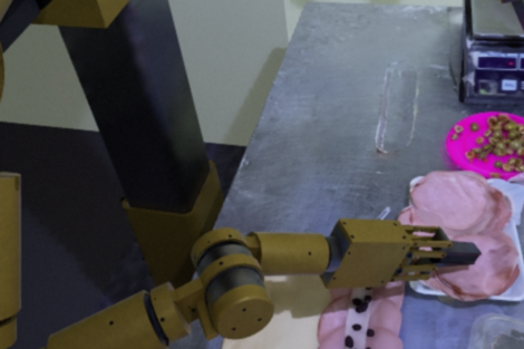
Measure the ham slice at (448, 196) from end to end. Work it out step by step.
True size ~ 11.2 cm
Endpoints: (424, 180), (481, 218)
Size in the image = sqrt((481 - 424)**2 + (218 - 180)**2) = 69 px
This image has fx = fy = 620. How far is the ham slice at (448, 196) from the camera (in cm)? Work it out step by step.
Depth = focal length * true size / size in the image = 620 * 11.2 / 69 = 100.6 cm
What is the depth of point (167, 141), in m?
1.117
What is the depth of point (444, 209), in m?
0.987
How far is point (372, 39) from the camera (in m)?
1.417
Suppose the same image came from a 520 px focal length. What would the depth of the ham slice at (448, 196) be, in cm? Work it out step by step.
Depth = focal length * true size / size in the image = 520 * 11.2 / 69 = 84.4 cm
